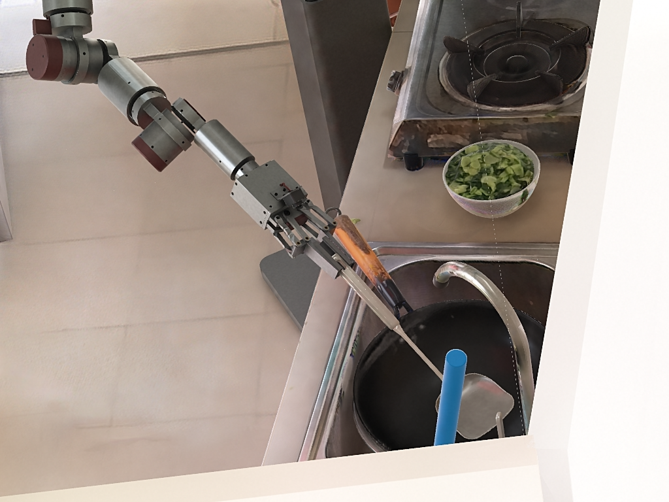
For this photo, is the metal tap spout @ 441,280 or the blue rod @ 451,397 closer to the camera?
The blue rod.
For this photo, is the spot at pixel 257,118 or the spot at pixel 490,355 closer to the camera?
The spot at pixel 490,355.
For this photo, is the pan support @ 570,51 or the spot at pixel 251,353 closer to the camera?
The pan support @ 570,51.
For this photo, is the spot at pixel 438,448 or the spot at pixel 643,99 closer to the camera?
The spot at pixel 438,448.
